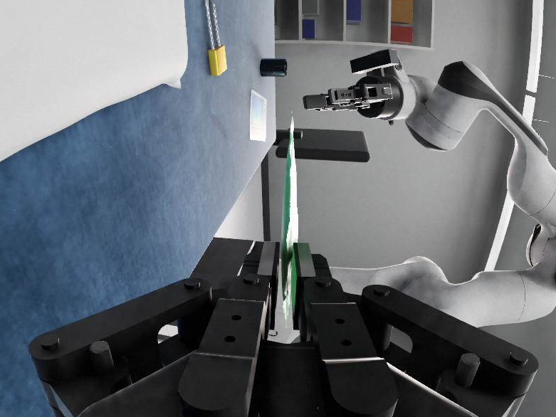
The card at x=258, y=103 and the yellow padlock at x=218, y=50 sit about 28.2 centimeters from each other.
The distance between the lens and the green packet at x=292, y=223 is 15.4 centimeters.
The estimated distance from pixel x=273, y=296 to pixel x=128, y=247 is 18.5 centimeters.
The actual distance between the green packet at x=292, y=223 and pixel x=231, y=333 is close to 8.2 centimeters.
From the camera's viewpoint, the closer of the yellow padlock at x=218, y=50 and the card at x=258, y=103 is the yellow padlock.
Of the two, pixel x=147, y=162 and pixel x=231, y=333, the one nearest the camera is pixel x=231, y=333.
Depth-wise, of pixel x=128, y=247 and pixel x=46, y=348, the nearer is pixel x=46, y=348.
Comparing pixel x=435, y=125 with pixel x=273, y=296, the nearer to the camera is pixel x=273, y=296.
